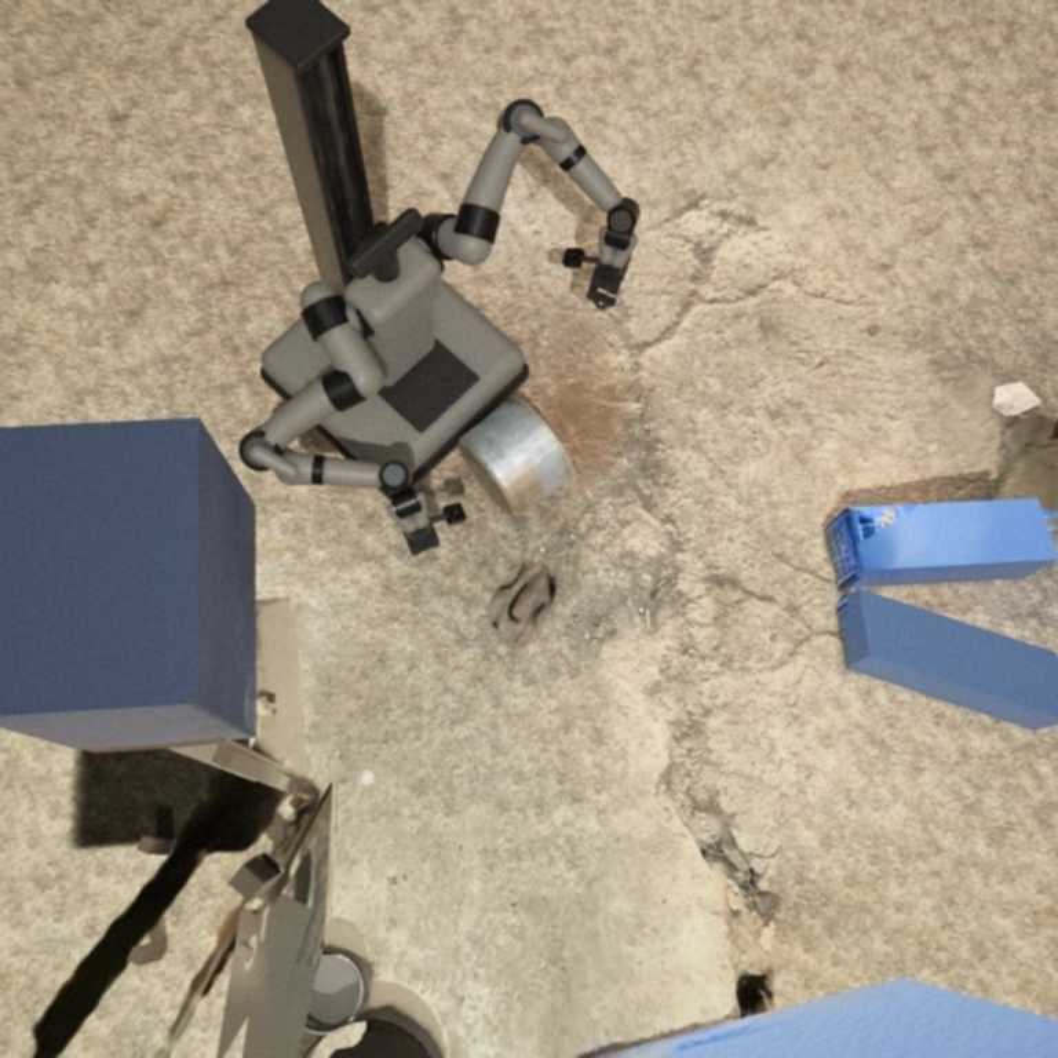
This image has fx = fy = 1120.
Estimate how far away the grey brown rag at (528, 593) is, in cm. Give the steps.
Physical size ≈ 20.2 cm
Edge pixels: (500, 633), (547, 566)
Size in the image = √((547 - 500)² + (633 - 566)²) = 82 px
Distance = focal length · physical size / size in the image = 1120 · 20.2 / 82 = 275.9 cm
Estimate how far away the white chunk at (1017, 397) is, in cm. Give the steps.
Physical size ≈ 11.1 cm
Edge pixels: (993, 404), (1034, 394)
Size in the image = √((1034 - 993)² + (404 - 394)²) = 42 px
Distance = focal length · physical size / size in the image = 1120 · 11.1 / 42 = 296.0 cm
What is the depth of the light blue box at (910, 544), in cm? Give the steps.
Physical size ≈ 50.9 cm
Edge pixels: (828, 549), (1050, 536)
Size in the image = √((1050 - 828)² + (549 - 536)²) = 222 px
Distance = focal length · physical size / size in the image = 1120 · 50.9 / 222 = 256.8 cm
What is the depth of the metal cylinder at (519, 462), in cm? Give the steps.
Physical size ≈ 23.6 cm
Edge pixels: (485, 417), (545, 497)
Size in the image = √((545 - 485)² + (497 - 417)²) = 100 px
Distance = focal length · physical size / size in the image = 1120 · 23.6 / 100 = 264.3 cm
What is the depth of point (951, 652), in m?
2.556
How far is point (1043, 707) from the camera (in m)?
2.527
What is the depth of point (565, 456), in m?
2.624
